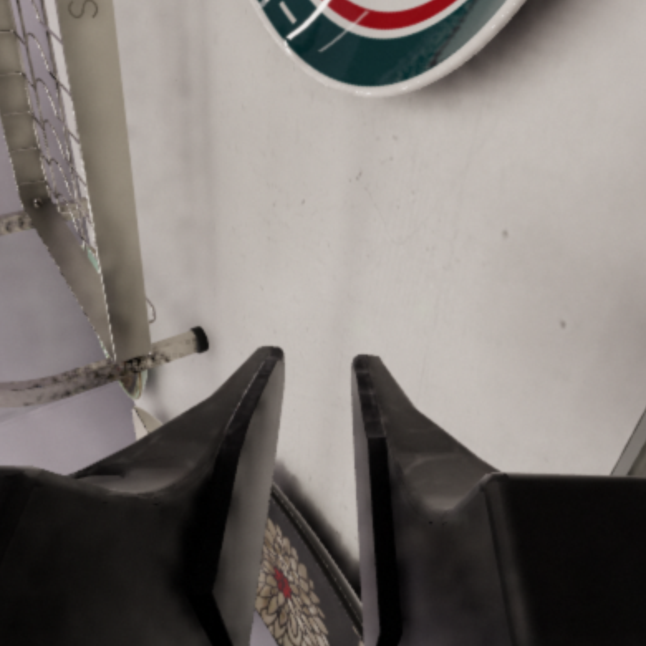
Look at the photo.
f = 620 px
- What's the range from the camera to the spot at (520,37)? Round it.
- It's 19 cm away.
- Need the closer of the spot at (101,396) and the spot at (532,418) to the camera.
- I'd say the spot at (532,418).
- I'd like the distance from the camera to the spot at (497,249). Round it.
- It's about 22 cm away.
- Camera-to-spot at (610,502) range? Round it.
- Depth: 3 cm.
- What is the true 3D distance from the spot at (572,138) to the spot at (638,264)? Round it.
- It comes to 4 cm.
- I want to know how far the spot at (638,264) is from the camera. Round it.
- Around 18 cm.
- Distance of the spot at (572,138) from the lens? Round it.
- 18 cm from the camera.
